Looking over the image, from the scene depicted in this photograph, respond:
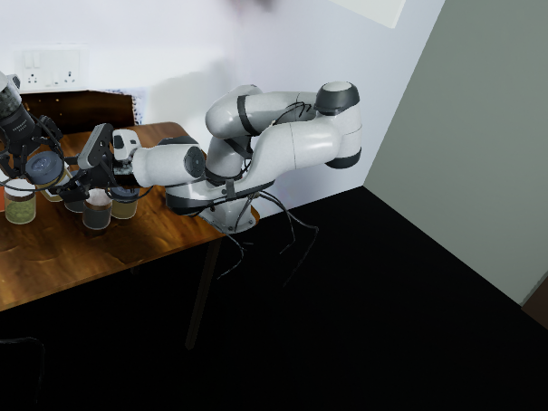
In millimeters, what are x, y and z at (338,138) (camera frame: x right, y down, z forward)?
(146, -154, 1085)

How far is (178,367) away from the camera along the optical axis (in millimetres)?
1842

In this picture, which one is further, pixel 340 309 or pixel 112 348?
pixel 340 309

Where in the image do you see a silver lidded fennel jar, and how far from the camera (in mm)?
(16, 213), 1208 mm

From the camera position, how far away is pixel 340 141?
1.135m

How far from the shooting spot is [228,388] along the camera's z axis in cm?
182.3

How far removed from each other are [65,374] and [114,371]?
16.6cm

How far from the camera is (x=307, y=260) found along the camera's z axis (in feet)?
8.358

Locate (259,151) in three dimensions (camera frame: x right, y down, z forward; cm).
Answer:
(-3.3, -12.1, 107.3)

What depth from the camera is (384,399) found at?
6.461ft

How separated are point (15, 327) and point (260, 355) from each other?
951 millimetres

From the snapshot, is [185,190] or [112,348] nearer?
[185,190]

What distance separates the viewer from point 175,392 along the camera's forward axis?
175.5 centimetres

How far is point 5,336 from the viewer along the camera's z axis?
1756 mm

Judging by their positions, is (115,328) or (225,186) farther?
(115,328)

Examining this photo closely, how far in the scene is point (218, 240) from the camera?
1.586 metres

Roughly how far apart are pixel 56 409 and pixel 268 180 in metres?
1.146

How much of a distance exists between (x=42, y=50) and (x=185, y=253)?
120.4 cm
